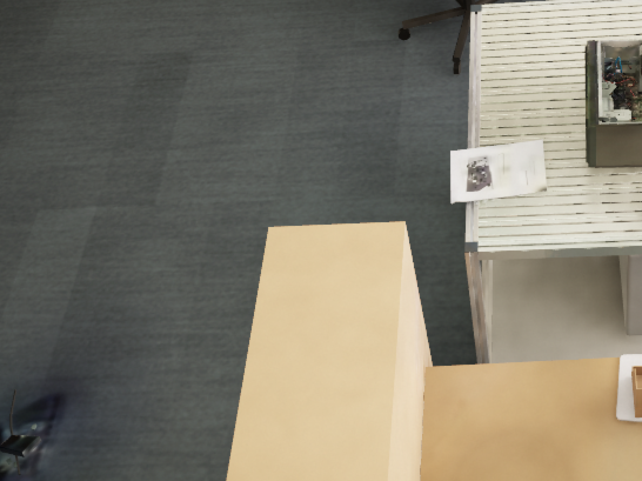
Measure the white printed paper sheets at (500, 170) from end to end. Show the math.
Physical size ≈ 29.5 cm
Opposite edges: (450, 177), (544, 165)
Apparent size = √((544 - 450)² + (177 - 165)²) = 95 px
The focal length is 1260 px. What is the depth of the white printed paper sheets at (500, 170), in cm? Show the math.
Depth = focal length × physical size / apparent size = 1260 × 29.5 / 95 = 391.3 cm
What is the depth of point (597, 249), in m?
3.709
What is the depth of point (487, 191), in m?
3.893
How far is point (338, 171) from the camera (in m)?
5.244
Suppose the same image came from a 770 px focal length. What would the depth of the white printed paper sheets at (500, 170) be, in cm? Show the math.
Depth = focal length × physical size / apparent size = 770 × 29.5 / 95 = 239.1 cm
